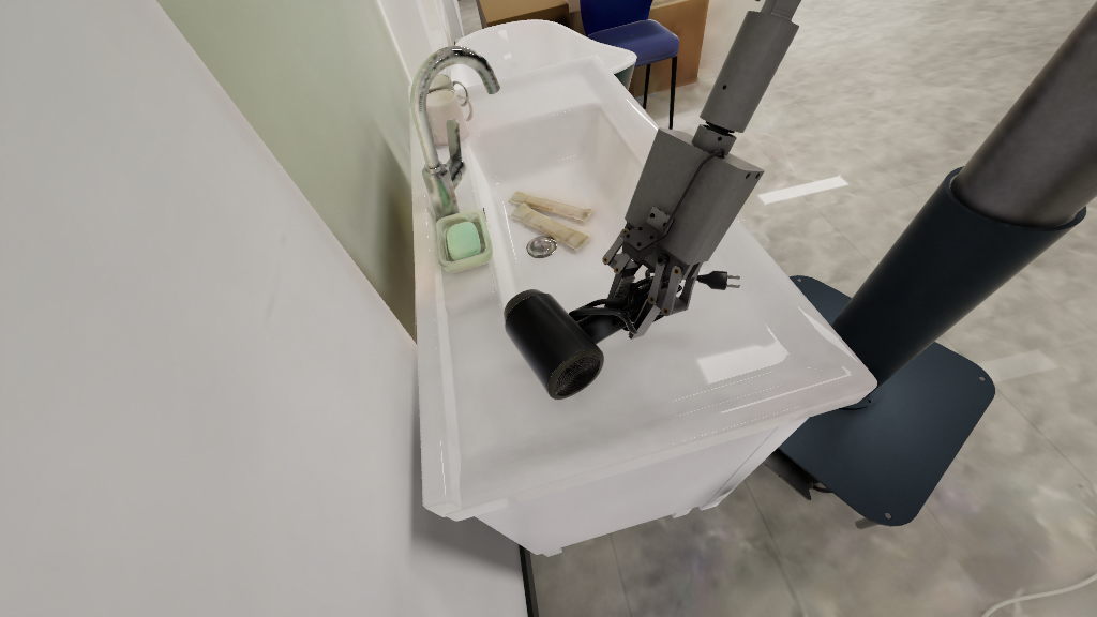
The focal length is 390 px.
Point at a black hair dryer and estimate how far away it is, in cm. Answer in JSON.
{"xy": [546, 340], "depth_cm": 40.5}
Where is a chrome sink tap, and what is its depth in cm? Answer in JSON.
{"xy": [444, 199], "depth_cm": 67.3}
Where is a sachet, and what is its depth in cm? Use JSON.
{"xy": [575, 212], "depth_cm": 88.5}
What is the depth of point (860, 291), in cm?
78.8
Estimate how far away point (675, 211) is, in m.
0.357
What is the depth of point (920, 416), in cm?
92.3
